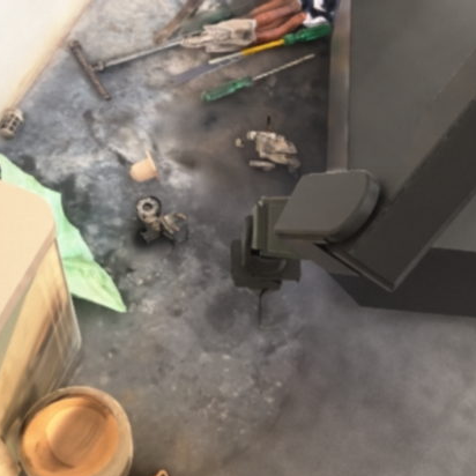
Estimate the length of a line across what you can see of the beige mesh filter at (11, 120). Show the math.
Real size ≈ 5.5 cm
Opposite edges: (3, 138), (17, 108)
Size in pixels = √((17 − 3)² + (138 − 108)²) = 33 px
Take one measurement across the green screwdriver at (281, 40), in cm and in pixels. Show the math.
Real size ≈ 24.6 cm
Opposite edges: (208, 62), (330, 27)
Size in pixels = √((330 − 208)² + (62 − 27)²) = 127 px
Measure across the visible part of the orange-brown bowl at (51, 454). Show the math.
Real size ≈ 11.8 cm
Opposite edges: (22, 440), (119, 440)
Size in pixels = 119 − 22 = 97 px
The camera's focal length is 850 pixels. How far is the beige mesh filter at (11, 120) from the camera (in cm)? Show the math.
Depth = focal length × real size ÷ size in pixels = 850 × 5.5 ÷ 33 = 141.7 cm
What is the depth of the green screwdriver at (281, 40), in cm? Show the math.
Depth = focal length × real size ÷ size in pixels = 850 × 24.6 ÷ 127 = 164.6 cm
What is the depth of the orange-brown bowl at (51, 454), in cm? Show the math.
Depth = focal length × real size ÷ size in pixels = 850 × 11.8 ÷ 97 = 103.4 cm
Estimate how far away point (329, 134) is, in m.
1.454
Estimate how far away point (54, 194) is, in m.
1.276
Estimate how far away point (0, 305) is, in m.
0.904
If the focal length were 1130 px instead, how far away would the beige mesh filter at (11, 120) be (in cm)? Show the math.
Depth = focal length × real size ÷ size in pixels = 1130 × 5.5 ÷ 33 = 188.3 cm
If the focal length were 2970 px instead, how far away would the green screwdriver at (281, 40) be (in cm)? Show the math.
Depth = focal length × real size ÷ size in pixels = 2970 × 24.6 ÷ 127 = 575.3 cm
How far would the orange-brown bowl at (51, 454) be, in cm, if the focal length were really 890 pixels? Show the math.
Depth = focal length × real size ÷ size in pixels = 890 × 11.8 ÷ 97 = 108.3 cm
